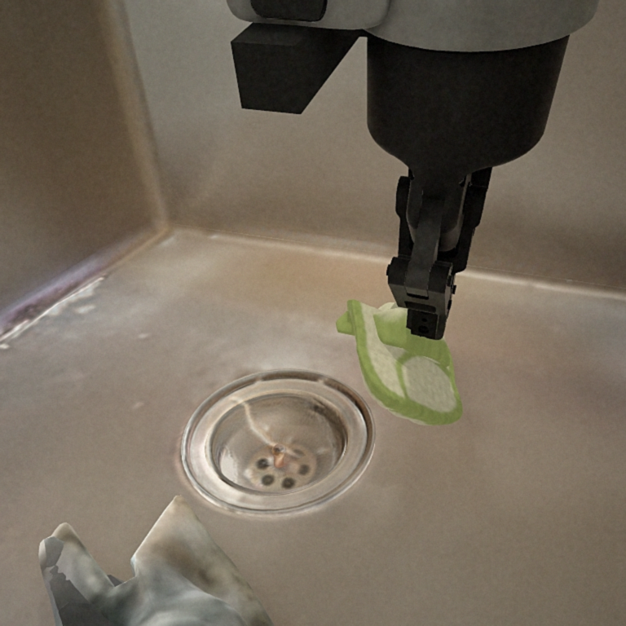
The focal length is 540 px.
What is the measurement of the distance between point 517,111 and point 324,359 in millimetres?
227

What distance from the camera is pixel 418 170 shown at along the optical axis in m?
0.214

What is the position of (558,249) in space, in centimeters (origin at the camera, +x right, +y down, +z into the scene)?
(18.3, -4.8, 39.9)

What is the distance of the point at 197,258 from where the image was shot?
49.7cm

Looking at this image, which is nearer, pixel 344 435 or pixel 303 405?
pixel 344 435

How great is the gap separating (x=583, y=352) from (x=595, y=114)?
154 millimetres

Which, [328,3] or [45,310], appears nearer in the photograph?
[328,3]

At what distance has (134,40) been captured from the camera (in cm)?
46.1

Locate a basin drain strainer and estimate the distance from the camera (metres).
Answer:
[303, 431], 0.365 metres

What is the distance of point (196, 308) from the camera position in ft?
1.436

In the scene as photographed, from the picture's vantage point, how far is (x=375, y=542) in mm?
259

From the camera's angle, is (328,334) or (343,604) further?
(328,334)

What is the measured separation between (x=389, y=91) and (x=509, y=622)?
216 millimetres

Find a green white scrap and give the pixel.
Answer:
(427,381)

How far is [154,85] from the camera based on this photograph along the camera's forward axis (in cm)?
47.5

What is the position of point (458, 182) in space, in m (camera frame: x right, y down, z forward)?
(0.058, -0.052, 0.213)

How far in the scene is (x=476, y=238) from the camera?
16.61 inches

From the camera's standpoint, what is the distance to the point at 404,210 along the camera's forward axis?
9.90 inches

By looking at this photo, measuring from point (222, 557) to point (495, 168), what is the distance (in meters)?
0.312
